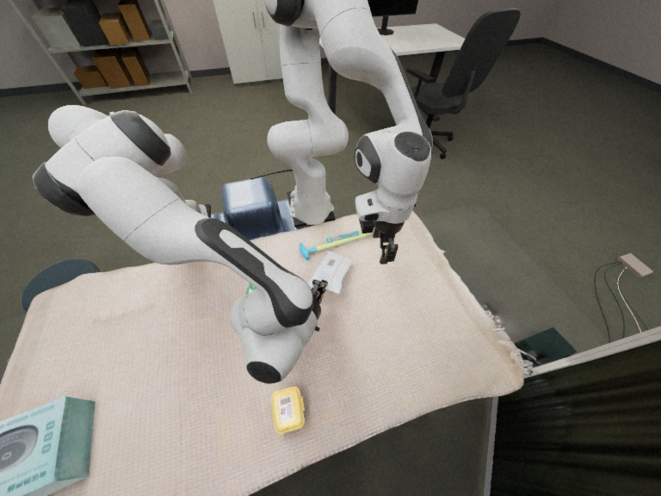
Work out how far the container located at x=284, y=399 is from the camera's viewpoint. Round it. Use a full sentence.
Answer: From the viewpoint of this photo, the container located at x=284, y=399 is 62 cm away.
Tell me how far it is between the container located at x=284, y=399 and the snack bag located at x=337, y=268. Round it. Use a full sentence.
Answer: In the real scene, the container located at x=284, y=399 and the snack bag located at x=337, y=268 are separated by 40 cm, point to point.
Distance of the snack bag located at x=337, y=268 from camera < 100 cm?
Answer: yep
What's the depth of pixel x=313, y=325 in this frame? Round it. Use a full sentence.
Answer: Looking through the camera, pixel x=313, y=325 is about 60 cm away.
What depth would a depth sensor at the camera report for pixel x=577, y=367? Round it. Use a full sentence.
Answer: From the viewpoint of this photo, pixel x=577, y=367 is 90 cm away.
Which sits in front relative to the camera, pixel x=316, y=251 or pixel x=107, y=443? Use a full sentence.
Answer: Weighing pixel x=316, y=251 against pixel x=107, y=443 for camera distance, the nearer is pixel x=107, y=443.
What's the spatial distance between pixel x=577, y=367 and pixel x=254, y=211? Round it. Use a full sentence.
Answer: The distance of pixel x=577, y=367 from pixel x=254, y=211 is about 132 cm.
